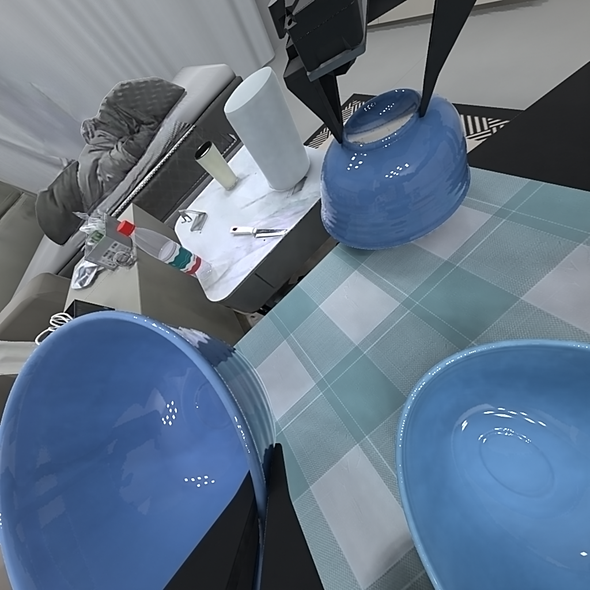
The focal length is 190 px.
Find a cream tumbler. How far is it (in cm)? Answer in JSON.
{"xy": [207, 160], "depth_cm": 63.6}
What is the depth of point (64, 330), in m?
0.100
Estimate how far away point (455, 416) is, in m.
0.172
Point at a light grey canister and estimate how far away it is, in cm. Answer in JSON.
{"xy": [264, 109], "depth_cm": 40.6}
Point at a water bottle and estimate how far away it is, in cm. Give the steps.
Pixel: (177, 259)
Edge pixels: (159, 259), (169, 239)
Span in the image = √((169 − 159)² + (259 − 239)²) = 22 px
Physical span ≈ 6.0 cm
Depth = focal length × physical span ÷ span in the image = 190 × 6.0 ÷ 22 = 51.8 cm
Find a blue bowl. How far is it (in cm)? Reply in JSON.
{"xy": [362, 185], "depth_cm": 17.9}
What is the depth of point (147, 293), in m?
0.484
